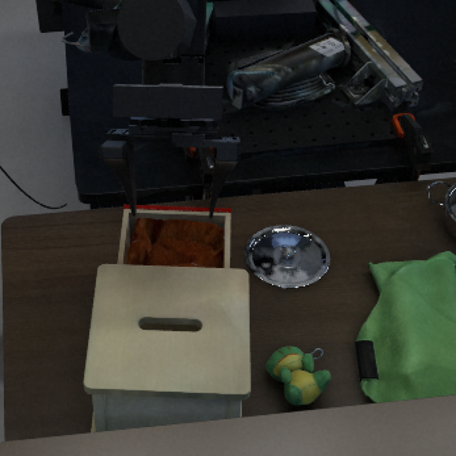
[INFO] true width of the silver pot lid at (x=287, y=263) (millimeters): 97
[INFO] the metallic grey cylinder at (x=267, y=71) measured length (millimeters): 176
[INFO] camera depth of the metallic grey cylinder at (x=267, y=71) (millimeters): 1180
